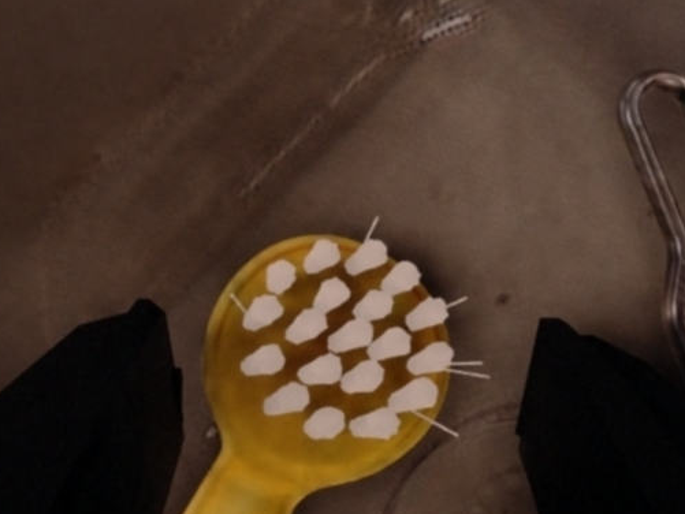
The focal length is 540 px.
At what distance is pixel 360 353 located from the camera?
0.290 feet

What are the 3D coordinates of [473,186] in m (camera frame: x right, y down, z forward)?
(0.025, -0.014, 0.104)

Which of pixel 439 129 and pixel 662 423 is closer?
pixel 662 423

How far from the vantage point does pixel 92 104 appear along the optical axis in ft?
0.280

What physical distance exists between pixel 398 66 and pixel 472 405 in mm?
66

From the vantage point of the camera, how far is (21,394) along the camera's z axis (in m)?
0.056

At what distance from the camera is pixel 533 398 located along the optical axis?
0.077 m

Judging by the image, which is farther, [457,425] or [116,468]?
[457,425]

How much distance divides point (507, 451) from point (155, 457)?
0.063m

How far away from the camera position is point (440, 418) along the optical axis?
101 mm

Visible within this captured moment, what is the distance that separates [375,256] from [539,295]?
0.041 metres

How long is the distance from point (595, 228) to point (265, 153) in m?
0.065

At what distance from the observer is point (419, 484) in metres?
0.100

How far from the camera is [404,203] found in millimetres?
104

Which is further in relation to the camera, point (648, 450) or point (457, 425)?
point (457, 425)

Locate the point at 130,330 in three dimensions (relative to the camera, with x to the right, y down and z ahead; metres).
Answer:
(-0.026, 0.009, 0.066)

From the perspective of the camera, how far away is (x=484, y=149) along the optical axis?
0.105 metres
